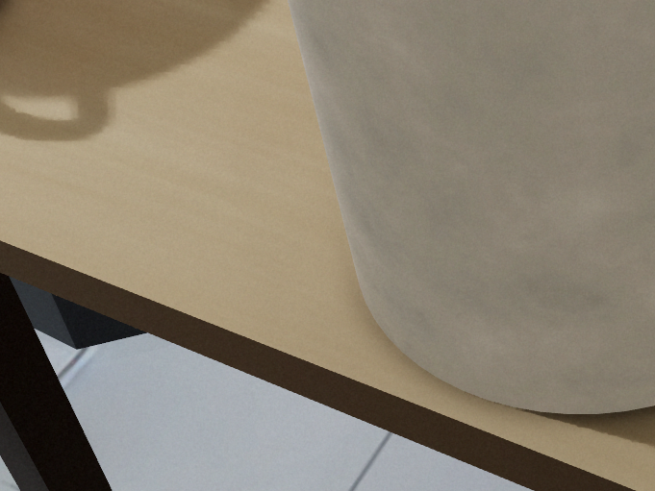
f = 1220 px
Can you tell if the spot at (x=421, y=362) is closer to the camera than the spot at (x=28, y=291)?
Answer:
Yes.
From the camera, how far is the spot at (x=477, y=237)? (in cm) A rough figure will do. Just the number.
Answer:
35
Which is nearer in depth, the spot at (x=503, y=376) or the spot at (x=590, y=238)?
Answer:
spot at (x=590, y=238)
